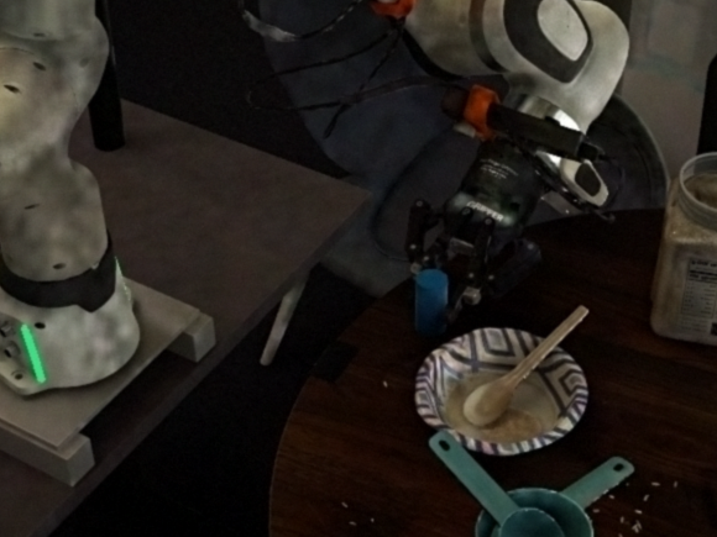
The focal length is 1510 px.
The camera depth at the small measuring cup at [518, 527] is 1.20 metres.
distance from the blue cylinder block at [424, 301] to the cream spoon at [477, 411] is roughly 0.12 metres
The blue cylinder block at [424, 301] appears at a camera distance of 1.37 metres.
Depth-wise, the spot at pixel [114, 340] exceeds the spot at pixel [61, 31] by 0.28 metres.
